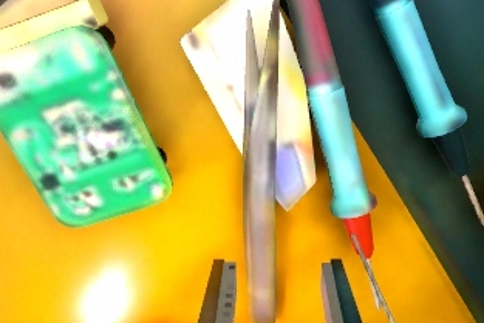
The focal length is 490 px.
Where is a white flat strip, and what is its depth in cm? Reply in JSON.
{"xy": [214, 67], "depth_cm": 16.3}
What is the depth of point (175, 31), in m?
0.16
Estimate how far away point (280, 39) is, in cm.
15.9
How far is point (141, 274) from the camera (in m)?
0.20
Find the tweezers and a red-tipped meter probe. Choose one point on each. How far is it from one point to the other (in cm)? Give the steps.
Tweezers: pixel (263, 132), depth ~ 16.5 cm
Red-tipped meter probe: pixel (344, 203), depth ~ 16.7 cm
Difference across the image ~ 3.6 cm
Depth difference = 16.7 - 16.5 = 0.2 cm
Straight-line distance = sqrt(difference across the image**2 + depth difference**2) = sqrt(3.6**2 + 0.2**2) = 3.6 cm
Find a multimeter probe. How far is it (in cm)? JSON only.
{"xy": [407, 56], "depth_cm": 15.4}
